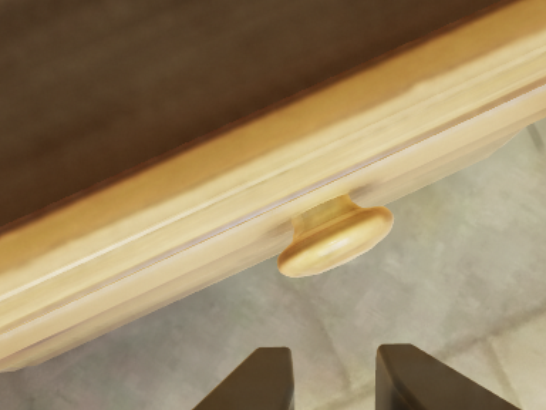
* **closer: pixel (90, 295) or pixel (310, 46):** pixel (90, 295)
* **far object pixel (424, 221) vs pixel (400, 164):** pixel (424, 221)
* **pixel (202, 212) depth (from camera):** 24.2 cm
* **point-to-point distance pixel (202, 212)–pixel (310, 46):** 15.1 cm
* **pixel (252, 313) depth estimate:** 100.0 cm
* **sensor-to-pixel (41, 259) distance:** 23.7 cm
